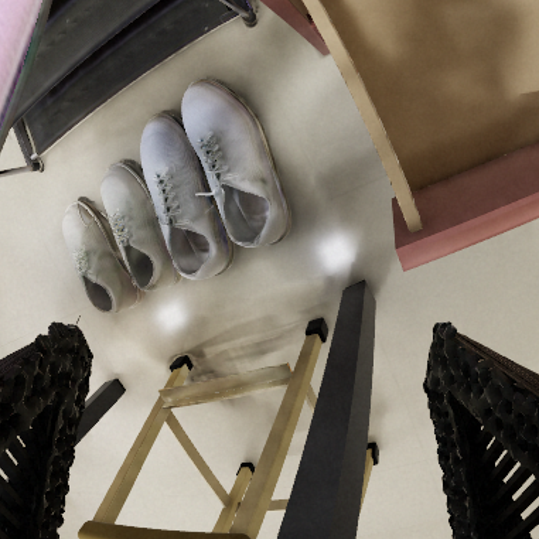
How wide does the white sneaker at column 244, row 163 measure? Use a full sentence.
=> The real-world width of the white sneaker at column 244, row 163 is close to 109 millimetres.
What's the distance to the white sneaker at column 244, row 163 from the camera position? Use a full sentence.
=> The white sneaker at column 244, row 163 lies at roughly 582 millimetres from the camera.
